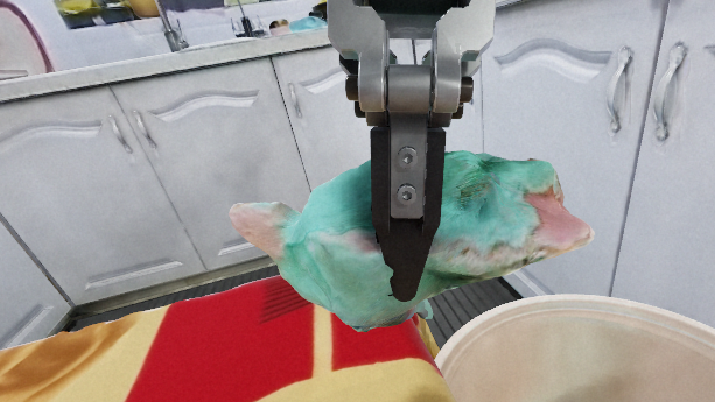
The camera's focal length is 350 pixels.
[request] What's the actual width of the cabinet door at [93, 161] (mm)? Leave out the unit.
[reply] 481
